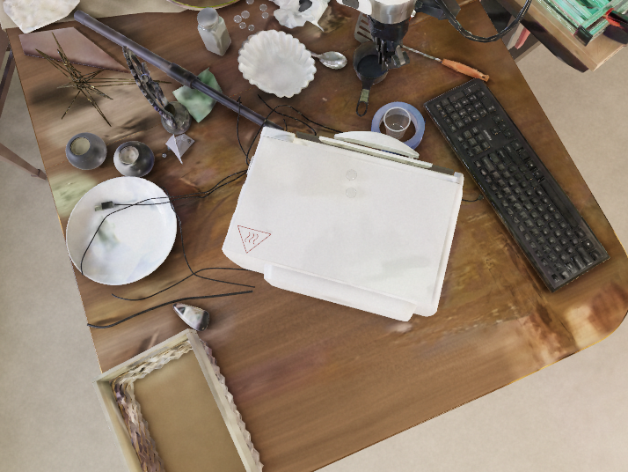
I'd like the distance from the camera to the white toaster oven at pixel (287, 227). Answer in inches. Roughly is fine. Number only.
34

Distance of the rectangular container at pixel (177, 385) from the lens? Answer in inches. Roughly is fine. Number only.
40

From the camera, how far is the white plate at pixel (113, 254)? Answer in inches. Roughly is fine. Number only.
43

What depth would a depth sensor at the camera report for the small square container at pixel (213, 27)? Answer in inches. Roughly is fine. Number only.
43

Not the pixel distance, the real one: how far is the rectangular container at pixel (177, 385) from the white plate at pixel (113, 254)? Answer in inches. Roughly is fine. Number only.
11

